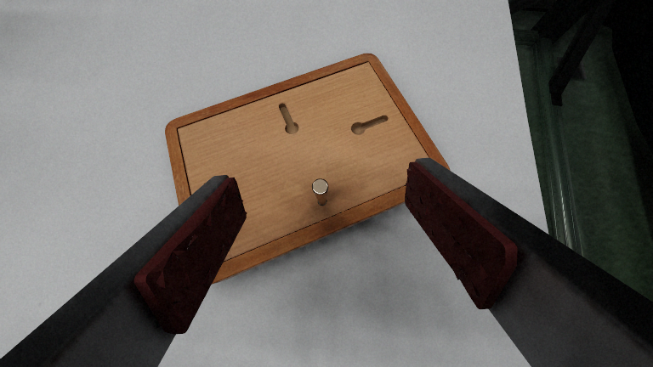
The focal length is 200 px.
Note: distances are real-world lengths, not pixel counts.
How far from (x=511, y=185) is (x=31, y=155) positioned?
386 millimetres

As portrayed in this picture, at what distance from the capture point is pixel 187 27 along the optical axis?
0.214 metres

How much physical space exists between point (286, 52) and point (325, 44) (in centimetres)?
3.9

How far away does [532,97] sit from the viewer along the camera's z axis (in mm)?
876

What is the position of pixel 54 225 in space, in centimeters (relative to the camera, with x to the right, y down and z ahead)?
(-20.3, 3.1, 15.3)

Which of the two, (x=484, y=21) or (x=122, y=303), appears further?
(x=484, y=21)

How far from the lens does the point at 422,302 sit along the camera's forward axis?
5.14 inches

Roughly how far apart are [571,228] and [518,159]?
841mm

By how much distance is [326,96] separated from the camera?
15.5 cm

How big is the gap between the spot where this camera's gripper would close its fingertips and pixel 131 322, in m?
0.053

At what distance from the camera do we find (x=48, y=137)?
0.177m

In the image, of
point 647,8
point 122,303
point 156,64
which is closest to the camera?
point 122,303

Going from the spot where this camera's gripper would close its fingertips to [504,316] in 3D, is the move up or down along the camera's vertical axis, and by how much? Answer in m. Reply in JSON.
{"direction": "down", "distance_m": 0.021}

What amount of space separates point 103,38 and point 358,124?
284mm

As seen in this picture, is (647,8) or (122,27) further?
(647,8)

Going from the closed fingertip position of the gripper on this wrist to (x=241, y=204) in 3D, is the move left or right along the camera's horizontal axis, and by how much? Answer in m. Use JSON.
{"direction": "left", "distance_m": 0.028}

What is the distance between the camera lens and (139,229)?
0.150 m

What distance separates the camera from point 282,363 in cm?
12.3

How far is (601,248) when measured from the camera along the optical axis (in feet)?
2.246

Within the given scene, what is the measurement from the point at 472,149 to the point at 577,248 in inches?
33.98

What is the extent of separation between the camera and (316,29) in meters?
0.208

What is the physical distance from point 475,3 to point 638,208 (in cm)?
110.6

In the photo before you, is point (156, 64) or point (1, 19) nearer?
point (156, 64)

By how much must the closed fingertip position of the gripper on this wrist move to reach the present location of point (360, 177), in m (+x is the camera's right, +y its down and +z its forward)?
(0.023, -0.007, 0.063)

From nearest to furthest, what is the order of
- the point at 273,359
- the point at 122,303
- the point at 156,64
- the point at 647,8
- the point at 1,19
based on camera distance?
1. the point at 122,303
2. the point at 273,359
3. the point at 156,64
4. the point at 1,19
5. the point at 647,8

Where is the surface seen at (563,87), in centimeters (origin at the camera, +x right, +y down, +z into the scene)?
(93.9, -38.3, 81.1)

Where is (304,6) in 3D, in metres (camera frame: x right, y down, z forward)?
(-0.023, -0.190, 0.219)
